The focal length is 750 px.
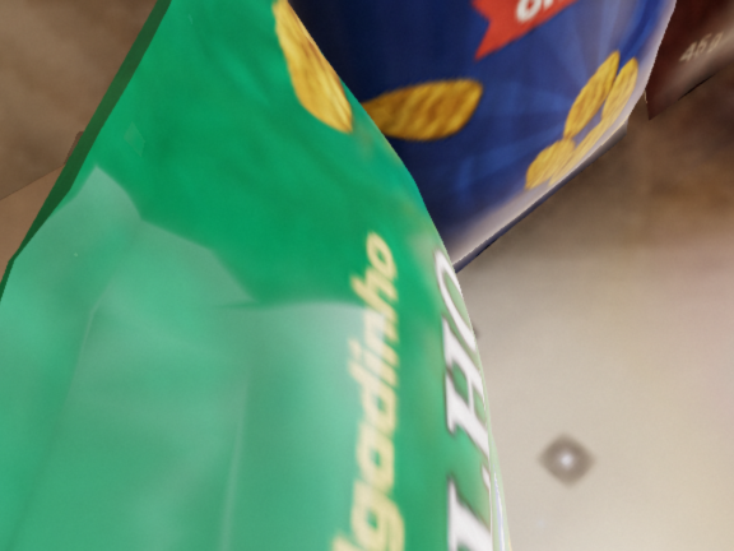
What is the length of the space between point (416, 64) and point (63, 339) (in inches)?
5.76

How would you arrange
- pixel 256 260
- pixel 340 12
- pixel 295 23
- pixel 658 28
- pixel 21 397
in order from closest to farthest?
pixel 21 397
pixel 256 260
pixel 295 23
pixel 340 12
pixel 658 28

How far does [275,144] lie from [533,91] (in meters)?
0.14

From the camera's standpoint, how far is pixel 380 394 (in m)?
0.09

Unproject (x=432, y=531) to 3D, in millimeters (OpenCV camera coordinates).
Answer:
(7, 29, 86)

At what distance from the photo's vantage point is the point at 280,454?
7.1 centimetres

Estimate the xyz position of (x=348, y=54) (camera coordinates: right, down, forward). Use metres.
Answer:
(-0.005, -0.054, 0.185)

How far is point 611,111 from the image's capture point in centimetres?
26.3

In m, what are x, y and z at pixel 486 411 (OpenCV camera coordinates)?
(0.019, 0.022, 0.122)

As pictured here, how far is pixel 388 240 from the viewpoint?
0.11 m

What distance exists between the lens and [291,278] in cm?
8.4

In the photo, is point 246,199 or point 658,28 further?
point 658,28

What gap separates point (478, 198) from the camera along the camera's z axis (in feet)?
0.77

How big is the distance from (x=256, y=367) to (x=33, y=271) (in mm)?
23

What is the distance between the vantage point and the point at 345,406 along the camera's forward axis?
8.1 centimetres

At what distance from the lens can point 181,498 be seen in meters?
0.06

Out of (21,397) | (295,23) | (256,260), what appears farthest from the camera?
(295,23)

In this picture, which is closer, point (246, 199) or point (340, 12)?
point (246, 199)

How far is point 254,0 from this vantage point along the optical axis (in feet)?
0.36

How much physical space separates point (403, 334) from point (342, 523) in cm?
3.0

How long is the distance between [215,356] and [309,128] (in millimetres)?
46

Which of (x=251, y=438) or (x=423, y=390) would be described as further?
(x=423, y=390)

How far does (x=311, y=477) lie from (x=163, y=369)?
18 mm
